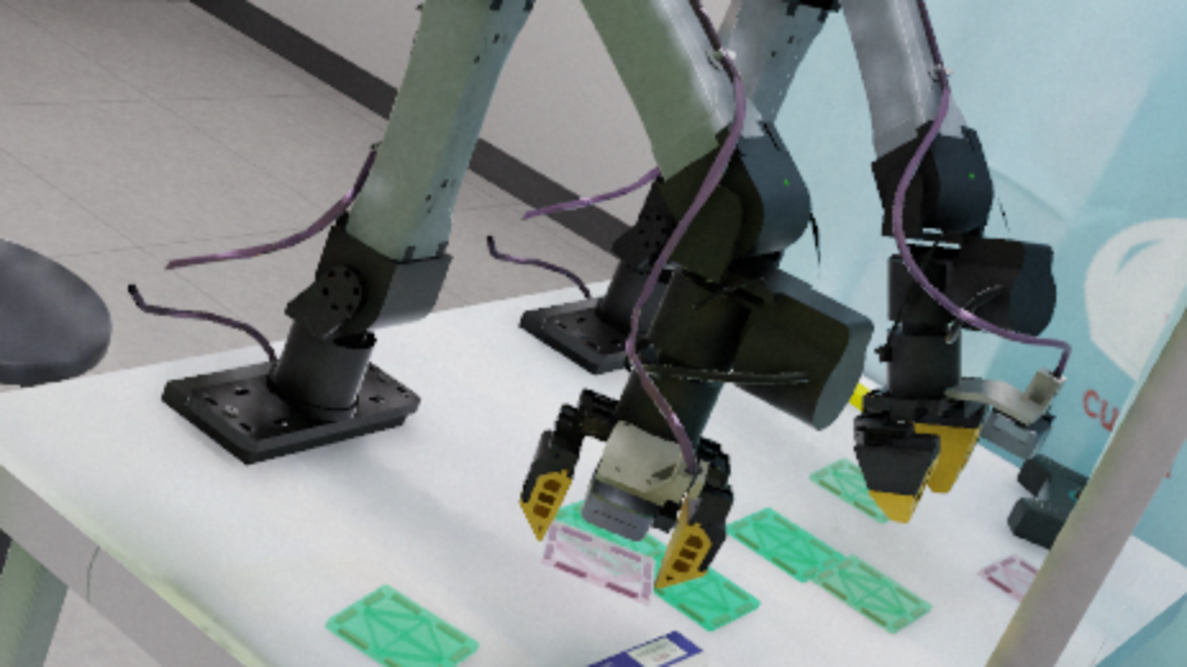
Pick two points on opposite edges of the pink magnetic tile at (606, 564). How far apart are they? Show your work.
Physical span ≈ 7.6 cm
Opposite edges: (543, 539), (653, 583)
Span in the image = √((653 − 543)² + (583 − 539)²) = 118 px
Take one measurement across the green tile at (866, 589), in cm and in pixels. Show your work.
Physical span ≈ 7.7 cm
Opposite edges: (829, 564), (914, 621)
Span in the image = √((914 − 829)² + (621 − 564)²) = 102 px
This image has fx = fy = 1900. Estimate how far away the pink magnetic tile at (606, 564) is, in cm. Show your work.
Distance = focal length × physical span ÷ span in the image = 1900 × 7.6 ÷ 118 = 122.4 cm
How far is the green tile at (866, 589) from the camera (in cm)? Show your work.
Distance = focal length × physical span ÷ span in the image = 1900 × 7.7 ÷ 102 = 143.4 cm
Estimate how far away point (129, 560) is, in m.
1.160
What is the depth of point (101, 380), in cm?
135.7
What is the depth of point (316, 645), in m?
1.146
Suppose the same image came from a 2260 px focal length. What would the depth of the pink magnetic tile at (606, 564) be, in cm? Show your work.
Distance = focal length × physical span ÷ span in the image = 2260 × 7.6 ÷ 118 = 145.6 cm
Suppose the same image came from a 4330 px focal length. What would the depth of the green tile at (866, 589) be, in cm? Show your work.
Distance = focal length × physical span ÷ span in the image = 4330 × 7.7 ÷ 102 = 326.9 cm
